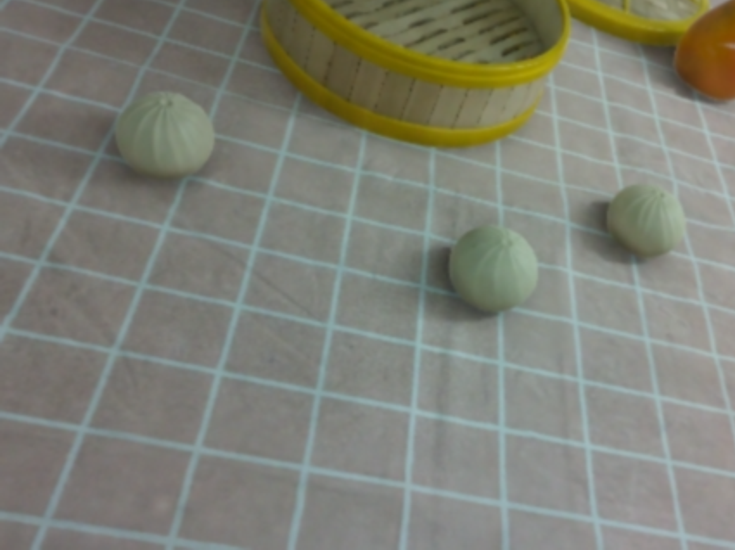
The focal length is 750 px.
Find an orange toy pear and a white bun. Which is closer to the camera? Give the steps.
Orange toy pear: pixel (732, 38), depth ~ 63.5 cm
White bun: pixel (645, 220), depth ~ 48.1 cm
Compare the depths: 48.1 < 63.5
Answer: white bun
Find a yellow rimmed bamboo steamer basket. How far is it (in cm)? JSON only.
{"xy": [306, 23], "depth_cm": 47.7}
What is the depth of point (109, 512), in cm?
30.0
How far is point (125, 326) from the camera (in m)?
0.355
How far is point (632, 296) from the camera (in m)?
0.476
